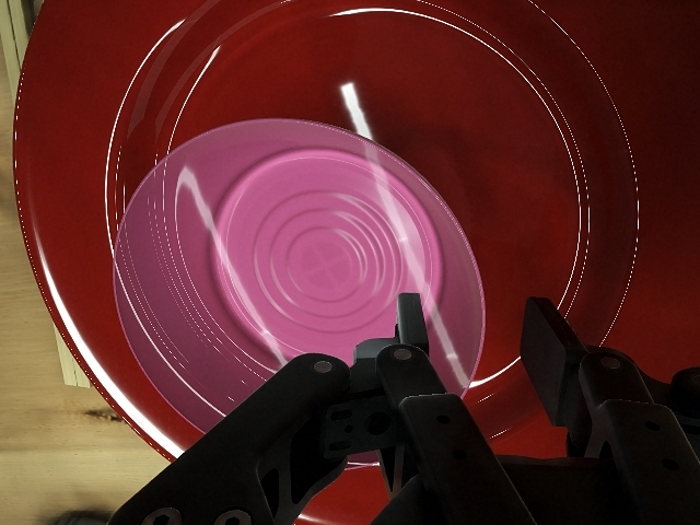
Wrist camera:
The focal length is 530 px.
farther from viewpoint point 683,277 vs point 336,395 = point 683,277
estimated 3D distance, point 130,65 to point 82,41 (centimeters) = 1.6
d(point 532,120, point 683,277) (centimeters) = 7.0
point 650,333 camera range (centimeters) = 17.5
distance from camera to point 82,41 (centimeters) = 18.1
